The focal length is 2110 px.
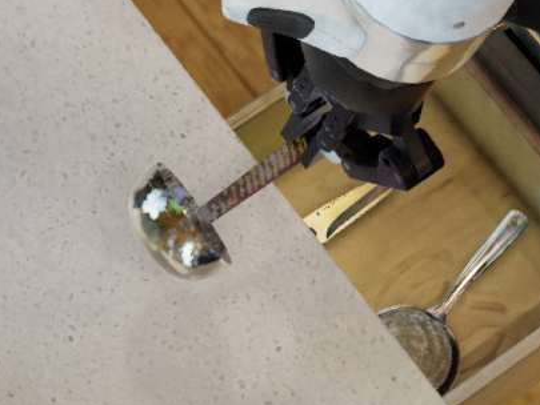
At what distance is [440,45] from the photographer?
94.5cm

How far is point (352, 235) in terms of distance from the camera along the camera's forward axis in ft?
5.110

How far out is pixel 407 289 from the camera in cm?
154.1

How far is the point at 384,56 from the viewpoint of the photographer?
3.156ft

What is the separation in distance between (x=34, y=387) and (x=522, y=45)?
42.00 inches

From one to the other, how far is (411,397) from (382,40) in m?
0.302

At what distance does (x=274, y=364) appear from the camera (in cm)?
119.7

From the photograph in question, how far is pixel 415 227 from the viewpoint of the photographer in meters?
1.559

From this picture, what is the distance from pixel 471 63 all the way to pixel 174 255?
0.466 m

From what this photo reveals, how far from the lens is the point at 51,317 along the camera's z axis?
1.209 m

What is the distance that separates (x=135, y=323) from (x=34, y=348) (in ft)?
0.193

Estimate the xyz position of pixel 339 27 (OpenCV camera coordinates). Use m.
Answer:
(0.031, -0.079, 0.953)

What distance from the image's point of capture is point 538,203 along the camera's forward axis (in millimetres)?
1546

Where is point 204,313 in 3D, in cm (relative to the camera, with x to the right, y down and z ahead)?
(-3.7, 6.4, 120.9)

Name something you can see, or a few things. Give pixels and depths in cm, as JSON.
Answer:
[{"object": "steel ladle", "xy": [199, 256], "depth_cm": 111.0}]
